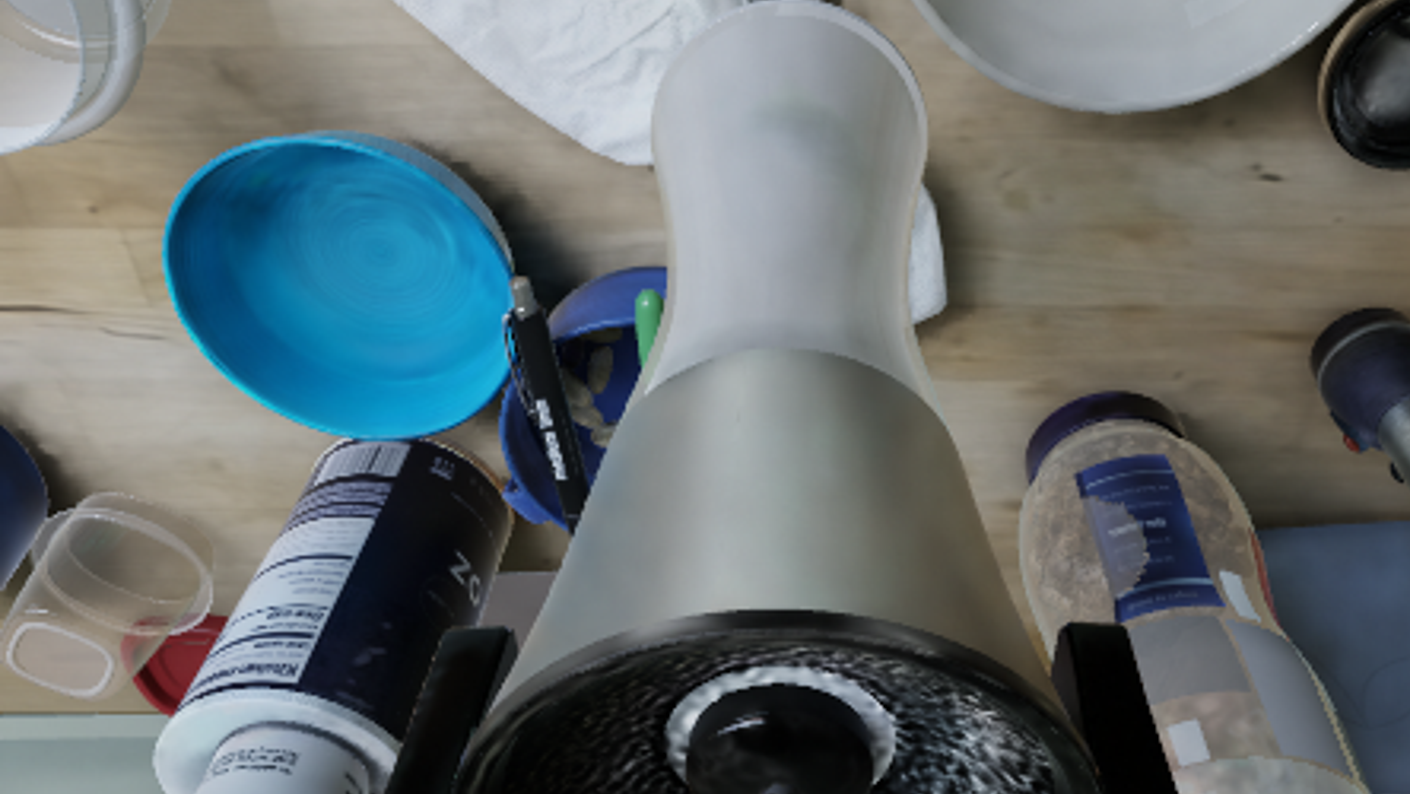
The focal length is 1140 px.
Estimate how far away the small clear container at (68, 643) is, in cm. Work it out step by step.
Physical span ≈ 8.2 cm
Edges: (76, 698), (147, 502)
Apparent span = sqrt((147 - 76)^2 + (698 - 502)^2) = 208 px
Depth = focal length * physical span / apparent span = 1140 * 8.2 / 208 = 44.9 cm
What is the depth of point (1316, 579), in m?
0.46
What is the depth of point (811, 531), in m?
0.10
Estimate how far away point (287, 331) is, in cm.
42.2
